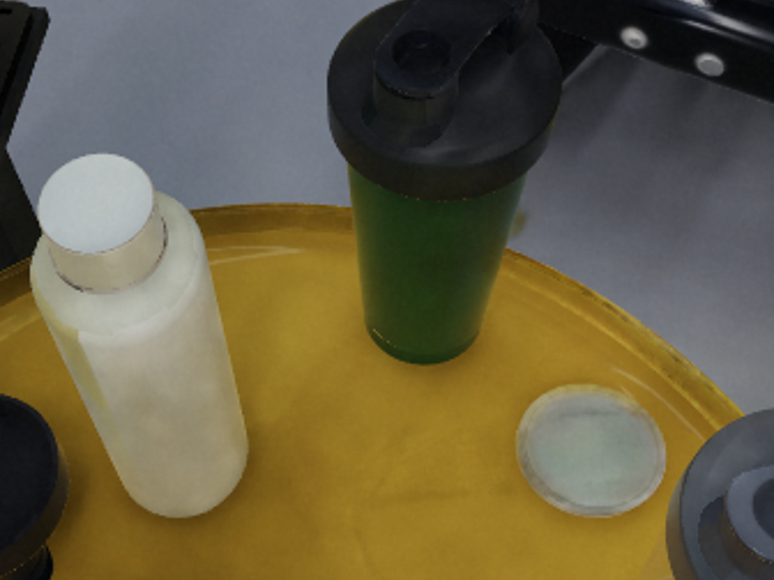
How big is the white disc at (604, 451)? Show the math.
True span ≈ 7.3 cm
Endpoints: (516, 451), (665, 451)
Span in the image = 665 - 516 = 149 px
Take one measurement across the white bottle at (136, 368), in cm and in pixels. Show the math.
True span ≈ 6.6 cm
Endpoints: (78, 391), (223, 335)
Span in the image = sqrt((223 - 78)^2 + (391 - 335)^2) = 155 px
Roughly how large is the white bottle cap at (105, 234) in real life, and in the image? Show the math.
True span ≈ 5.0 cm
Endpoints: (80, 158), (123, 287)
Span in the image = sqrt((123 - 80)^2 + (287 - 158)^2) = 136 px
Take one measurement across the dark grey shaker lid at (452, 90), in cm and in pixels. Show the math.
True span ≈ 9.3 cm
Endpoints: (338, 46), (552, 129)
Span in the image = sqrt((552 - 338)^2 + (129 - 46)^2) = 230 px
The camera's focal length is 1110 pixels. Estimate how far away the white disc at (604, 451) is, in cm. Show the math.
Depth = focal length * true span / span in the image = 1110 * 7.3 / 149 = 54.4 cm
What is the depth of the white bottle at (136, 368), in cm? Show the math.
Depth = focal length * true span / span in the image = 1110 * 6.6 / 155 = 47.3 cm
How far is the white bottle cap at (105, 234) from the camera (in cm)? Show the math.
Depth = focal length * true span / span in the image = 1110 * 5.0 / 136 = 40.8 cm
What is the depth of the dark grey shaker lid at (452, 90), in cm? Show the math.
Depth = focal length * true span / span in the image = 1110 * 9.3 / 230 = 44.9 cm
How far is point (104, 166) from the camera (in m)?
0.404
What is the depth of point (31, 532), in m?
0.521
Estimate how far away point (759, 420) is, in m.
0.391
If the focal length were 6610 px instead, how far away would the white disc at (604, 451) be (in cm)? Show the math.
Depth = focal length * true span / span in the image = 6610 * 7.3 / 149 = 323.8 cm
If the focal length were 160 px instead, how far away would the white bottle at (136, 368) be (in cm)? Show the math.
Depth = focal length * true span / span in the image = 160 * 6.6 / 155 = 6.8 cm
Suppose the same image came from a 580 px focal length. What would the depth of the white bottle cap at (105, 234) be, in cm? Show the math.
Depth = focal length * true span / span in the image = 580 * 5.0 / 136 = 21.3 cm
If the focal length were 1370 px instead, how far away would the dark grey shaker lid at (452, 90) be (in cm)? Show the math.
Depth = focal length * true span / span in the image = 1370 * 9.3 / 230 = 55.4 cm
